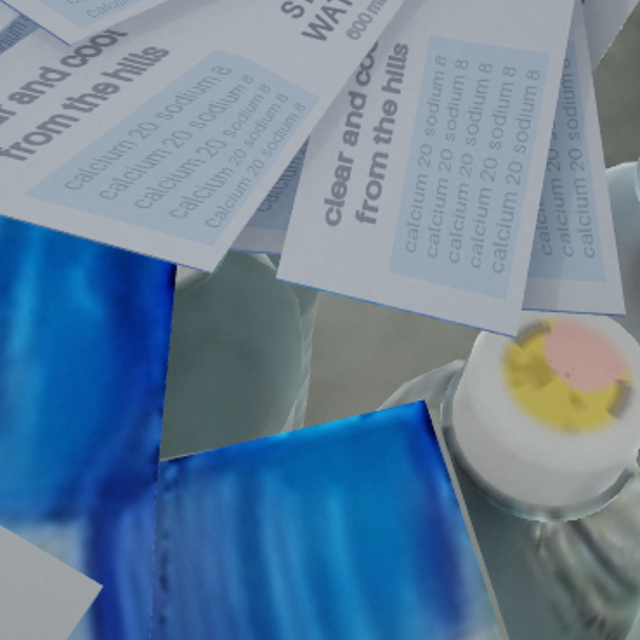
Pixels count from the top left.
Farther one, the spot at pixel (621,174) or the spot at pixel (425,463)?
The spot at pixel (621,174).
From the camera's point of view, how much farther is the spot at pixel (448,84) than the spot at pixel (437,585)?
3.5 centimeters.
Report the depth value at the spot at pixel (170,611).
13.9 centimeters.
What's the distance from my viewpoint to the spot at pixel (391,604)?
14.2 centimeters.
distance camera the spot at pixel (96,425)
14.7 centimeters.
